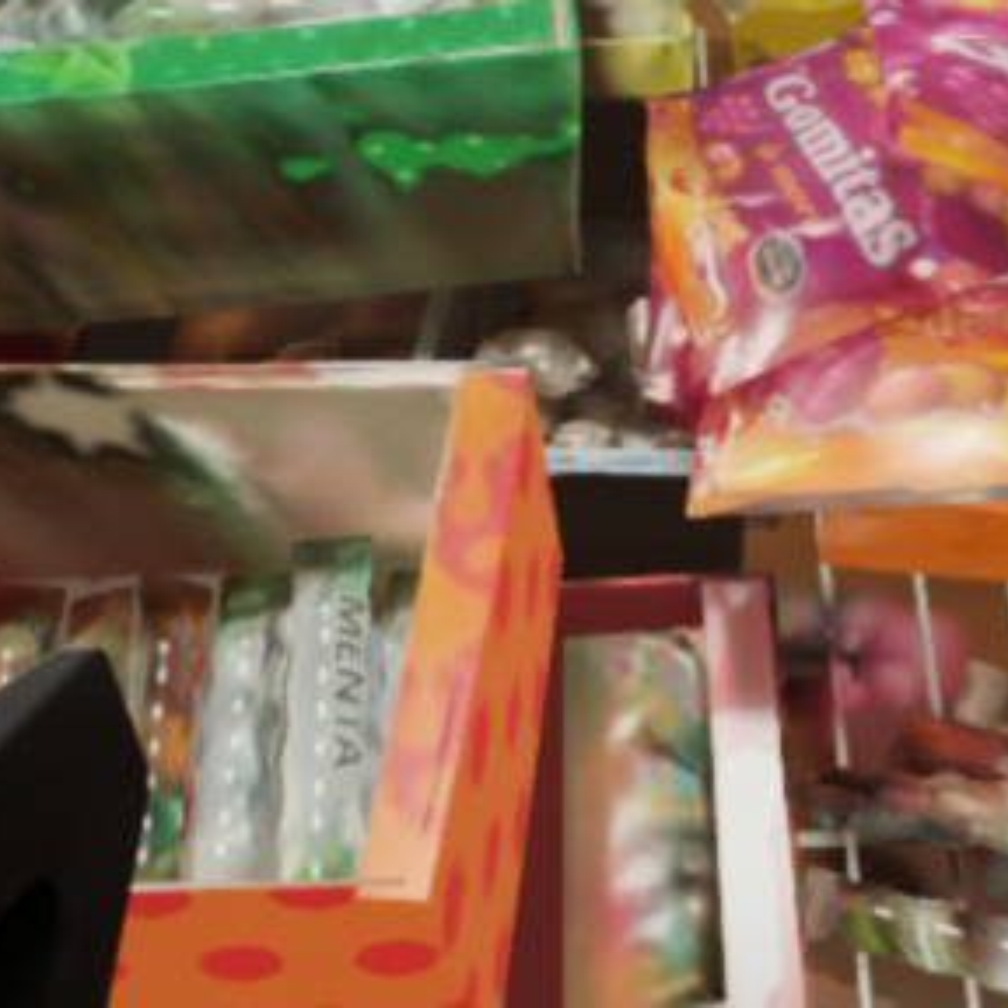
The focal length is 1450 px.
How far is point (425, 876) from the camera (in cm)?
22.6
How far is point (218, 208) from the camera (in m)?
0.332
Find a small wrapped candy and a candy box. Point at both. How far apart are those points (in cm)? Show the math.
Small wrapped candy: at (918, 925), depth ≈ 33.9 cm
Candy box: at (64, 155), depth ≈ 31.3 cm
Gap across the image ≈ 25.7 cm
Depth gap = 33.9 - 31.3 = 2.6 cm
Distance = √(gap across the image² + depth gap²) = √(25.7² + 2.6²) = 25.8 cm
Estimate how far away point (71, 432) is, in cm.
29.9
